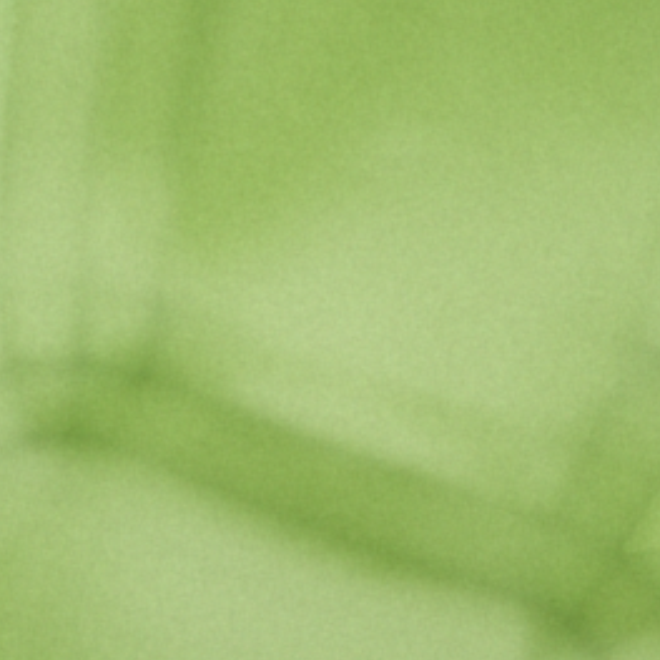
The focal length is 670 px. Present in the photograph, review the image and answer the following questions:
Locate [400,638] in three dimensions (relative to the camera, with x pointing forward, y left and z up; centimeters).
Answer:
(7.0, -0.9, -3.5)

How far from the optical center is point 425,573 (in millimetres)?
77

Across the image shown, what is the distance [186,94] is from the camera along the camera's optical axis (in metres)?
0.074

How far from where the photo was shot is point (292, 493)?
0.082m

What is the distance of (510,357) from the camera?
2.97 inches

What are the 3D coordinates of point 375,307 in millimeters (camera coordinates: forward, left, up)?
(75, -5, 3)

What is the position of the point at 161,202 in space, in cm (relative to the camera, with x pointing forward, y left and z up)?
(7.9, 2.1, 1.6)

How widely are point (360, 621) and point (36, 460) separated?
0.150ft

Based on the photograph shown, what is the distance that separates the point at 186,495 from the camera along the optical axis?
8.1cm

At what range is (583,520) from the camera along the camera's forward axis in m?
0.077

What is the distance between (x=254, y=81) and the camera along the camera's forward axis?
71mm

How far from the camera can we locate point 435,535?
3.10 inches

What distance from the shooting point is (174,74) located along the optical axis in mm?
74
